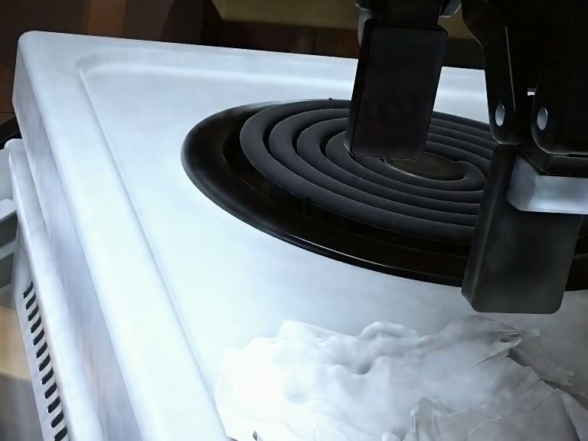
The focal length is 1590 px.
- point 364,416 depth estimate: 43.3 cm.
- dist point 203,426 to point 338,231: 15.5 cm.
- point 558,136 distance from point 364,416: 15.0 cm.
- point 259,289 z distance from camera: 50.9 cm.
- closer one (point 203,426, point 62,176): Point 203,426.
